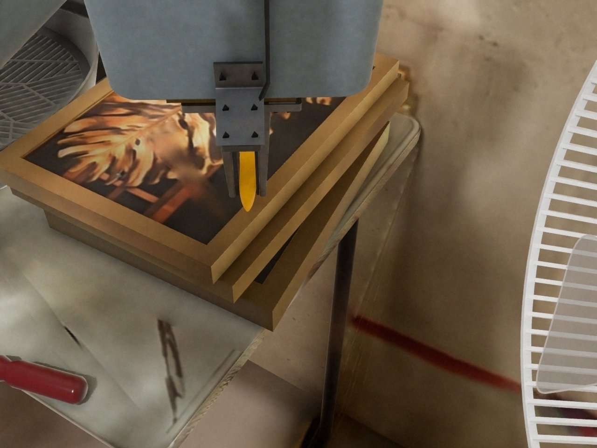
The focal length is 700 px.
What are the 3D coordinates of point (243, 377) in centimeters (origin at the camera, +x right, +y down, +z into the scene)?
(-10.4, 29.0, 132.7)

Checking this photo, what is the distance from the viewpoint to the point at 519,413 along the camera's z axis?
99.3 cm

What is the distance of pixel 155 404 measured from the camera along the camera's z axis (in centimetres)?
52.2

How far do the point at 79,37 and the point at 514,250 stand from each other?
1.799ft

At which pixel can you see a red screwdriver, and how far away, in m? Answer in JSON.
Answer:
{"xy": [31, 381], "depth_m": 0.513}

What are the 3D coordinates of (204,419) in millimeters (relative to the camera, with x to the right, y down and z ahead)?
(-169, 352, 1265)

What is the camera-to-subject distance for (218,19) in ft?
1.186

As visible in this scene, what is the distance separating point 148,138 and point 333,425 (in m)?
0.808

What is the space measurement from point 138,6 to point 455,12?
0.401m

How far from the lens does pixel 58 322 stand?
57.4 centimetres

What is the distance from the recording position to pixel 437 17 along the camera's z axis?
68.2cm

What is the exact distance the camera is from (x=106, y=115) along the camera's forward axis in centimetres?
62.8

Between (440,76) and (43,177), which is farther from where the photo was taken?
(440,76)

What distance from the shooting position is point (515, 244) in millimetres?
805

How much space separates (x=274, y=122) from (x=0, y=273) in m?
0.272

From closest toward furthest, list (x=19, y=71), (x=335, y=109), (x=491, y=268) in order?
(x=335, y=109) → (x=19, y=71) → (x=491, y=268)

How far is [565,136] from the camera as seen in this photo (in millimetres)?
477

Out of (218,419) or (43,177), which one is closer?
(43,177)
